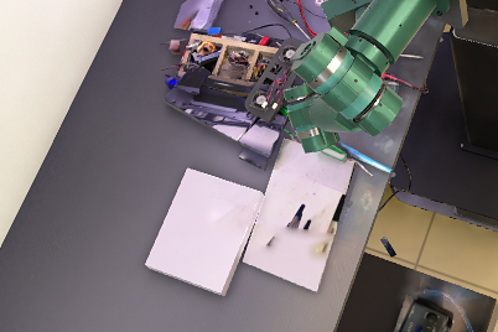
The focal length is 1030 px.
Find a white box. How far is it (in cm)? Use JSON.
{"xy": [187, 232], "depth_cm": 221.0}
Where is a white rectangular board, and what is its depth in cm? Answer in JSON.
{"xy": [294, 192], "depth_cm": 221.3}
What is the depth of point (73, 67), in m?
2.447
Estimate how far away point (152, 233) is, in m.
2.261
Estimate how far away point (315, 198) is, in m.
2.194
